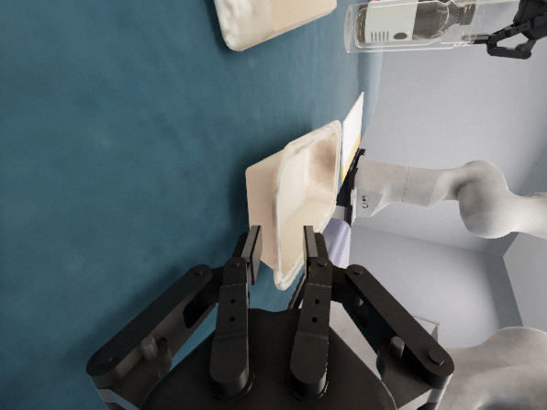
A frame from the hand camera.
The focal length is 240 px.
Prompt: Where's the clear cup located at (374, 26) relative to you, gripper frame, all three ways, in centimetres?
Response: Right: 13 cm, then up: 18 cm, then forward: 29 cm.

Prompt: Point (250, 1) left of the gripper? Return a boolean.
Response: True

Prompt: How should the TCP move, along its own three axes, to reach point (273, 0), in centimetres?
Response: Left: 0 cm, then up: 14 cm, then forward: 2 cm.

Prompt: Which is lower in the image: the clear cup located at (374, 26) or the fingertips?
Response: The fingertips.

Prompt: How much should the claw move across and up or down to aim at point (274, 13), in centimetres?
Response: Left: 0 cm, then up: 14 cm.

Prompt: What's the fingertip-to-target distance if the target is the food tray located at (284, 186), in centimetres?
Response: Approx. 10 cm.

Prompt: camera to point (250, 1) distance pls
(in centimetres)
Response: Approx. 13 cm.

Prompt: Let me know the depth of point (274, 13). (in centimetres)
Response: Approx. 13 cm.

